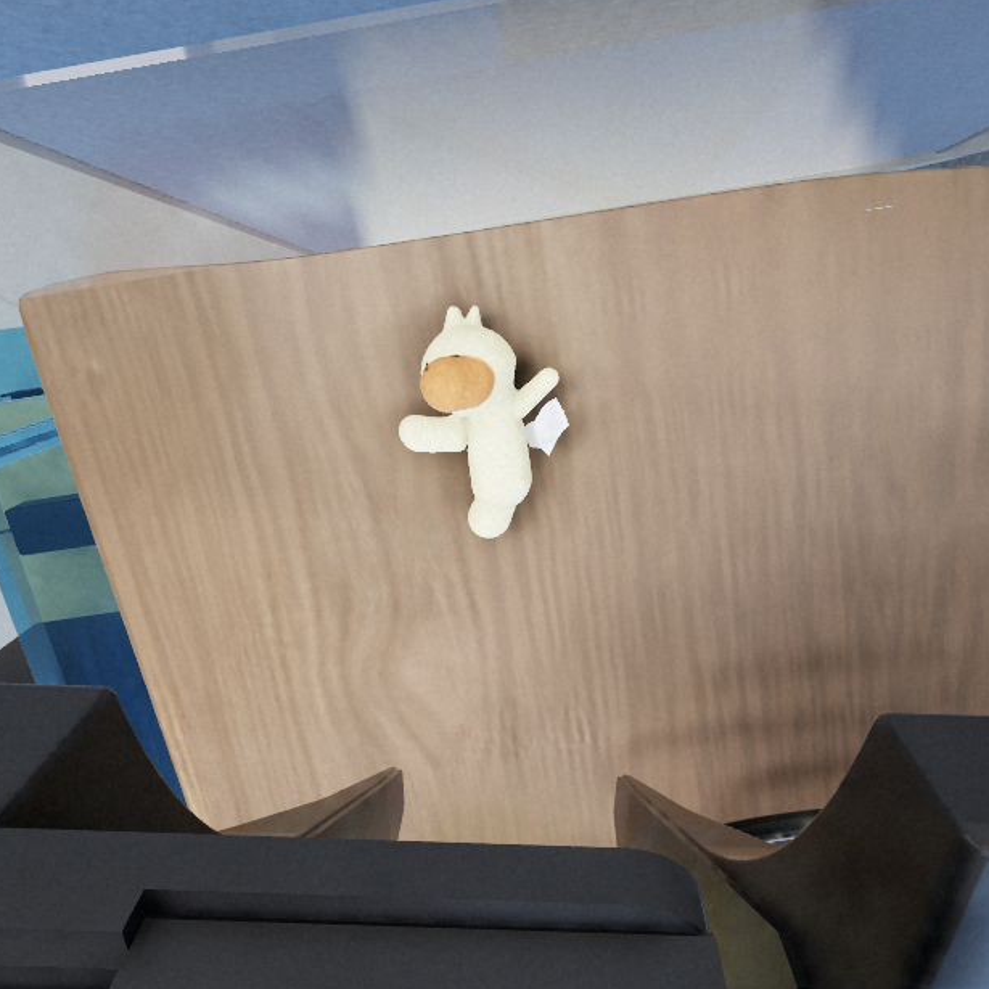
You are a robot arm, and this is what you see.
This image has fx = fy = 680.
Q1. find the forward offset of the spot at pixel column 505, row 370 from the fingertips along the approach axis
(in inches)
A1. 4.0 in

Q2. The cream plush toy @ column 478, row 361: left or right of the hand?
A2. left

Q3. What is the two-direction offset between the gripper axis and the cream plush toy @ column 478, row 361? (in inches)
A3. left: 0.5 in, up: 2.6 in

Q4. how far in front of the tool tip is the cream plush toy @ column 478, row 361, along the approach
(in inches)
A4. 3.8 in

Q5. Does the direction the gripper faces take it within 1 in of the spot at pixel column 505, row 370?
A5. no

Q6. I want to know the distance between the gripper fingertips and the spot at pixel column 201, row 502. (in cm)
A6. 16.6 cm

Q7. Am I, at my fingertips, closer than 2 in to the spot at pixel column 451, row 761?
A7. no

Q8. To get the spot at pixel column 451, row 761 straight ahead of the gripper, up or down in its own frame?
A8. down

